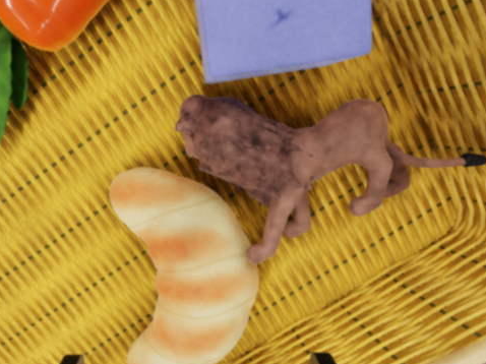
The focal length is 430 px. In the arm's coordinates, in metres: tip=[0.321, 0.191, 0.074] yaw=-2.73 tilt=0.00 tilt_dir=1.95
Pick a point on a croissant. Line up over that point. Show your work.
Croissant: at (208, 322)
Where the gripper would land: (195, 297)
Error right in the picture: about 0.007 m
Error up in the picture: about -0.014 m
Picture right, in the arm's axes = (cos(yaw), sin(yaw)) = (cos(-2.73), sin(-2.73)) = (-0.916, -0.400)
Picture up, in the arm's axes = (-sin(yaw), cos(yaw)) = (0.400, -0.916)
Move = error right * picture right + error up * picture up = 0.007 * (-0.916, -0.400) + (-0.014) * (0.400, -0.916) = (-0.012, 0.010) m
Goal = tip + move = (0.321, 0.191) + (-0.012, 0.010) = (0.309, 0.201) m
Length of the move = sqrt((-0.012)^2 + 0.010^2) = 0.016 m
Lined up already (within 0.02 m)? 0.016 < 0.02, so yes
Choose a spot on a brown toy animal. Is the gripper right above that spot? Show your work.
Brown toy animal: at (295, 165)
Where the gripper would land: (195, 297)
Error right in the picture: about 0.045 m
Error up in the picture: about 0.064 m
Picture right, in the arm's axes = (cos(yaw), sin(yaw)) = (cos(-2.73), sin(-2.73)) = (-0.916, -0.400)
Picture up, in the arm's axes = (-sin(yaw), cos(yaw)) = (0.400, -0.916)
Move = error right * picture right + error up * picture up = 0.045 * (-0.916, -0.400) + 0.064 * (0.400, -0.916) = (-0.016, -0.077) m
Goal = tip + move = (0.321, 0.191) + (-0.016, -0.077) = (0.305, 0.114) m
Length of the move = sqrt((-0.016)^2 + (-0.077)^2) = 0.079 m
Lined up (within 0.02 m)? 0.079 >= 0.02, so no
